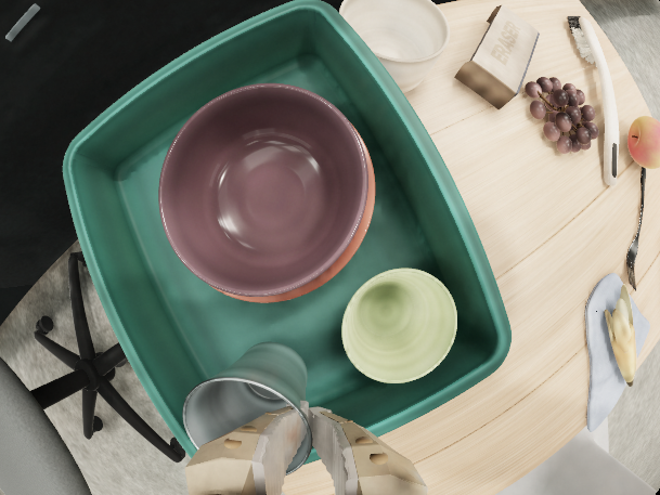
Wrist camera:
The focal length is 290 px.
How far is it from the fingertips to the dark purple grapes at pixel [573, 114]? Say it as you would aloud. Three hundred eighty-five millimetres.
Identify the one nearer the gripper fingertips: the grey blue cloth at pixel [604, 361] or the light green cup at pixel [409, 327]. The light green cup.
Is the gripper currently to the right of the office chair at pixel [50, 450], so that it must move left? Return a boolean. True
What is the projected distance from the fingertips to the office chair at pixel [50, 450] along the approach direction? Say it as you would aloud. Fifty-three millimetres.
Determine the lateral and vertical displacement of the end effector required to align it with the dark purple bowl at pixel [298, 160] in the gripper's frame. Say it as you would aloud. Left by eight millimetres and up by one hundred eighty-one millimetres.
